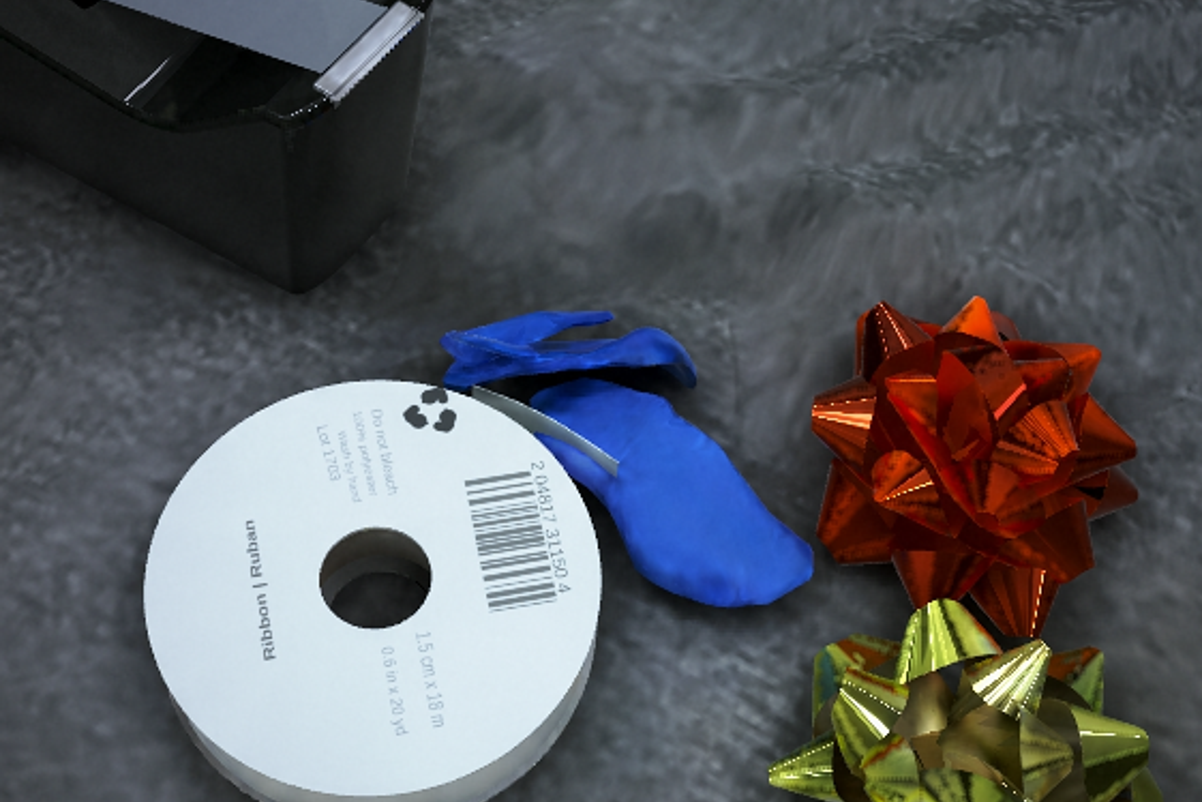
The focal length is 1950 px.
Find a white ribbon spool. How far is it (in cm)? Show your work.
Pixel: (238, 524)
Endpoints: (146, 573), (595, 632)
Size in pixels = sqrt((595 - 146)**2 + (632 - 573)**2) = 453 px
Physical size ~ 8.1 cm
Depth = focal length * physical size / size in pixels = 1950 * 8.1 / 453 = 34.9 cm
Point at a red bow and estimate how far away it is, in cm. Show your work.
Pixel: (969, 505)
Endpoints: (840, 384), (1088, 525)
Size in pixels = sqrt((1088 - 840)**2 + (525 - 384)**2) = 285 px
Physical size ~ 5.5 cm
Depth = focal length * physical size / size in pixels = 1950 * 5.5 / 285 = 37.6 cm
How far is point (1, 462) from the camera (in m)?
0.381
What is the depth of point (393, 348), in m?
0.401
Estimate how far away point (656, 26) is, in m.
0.449
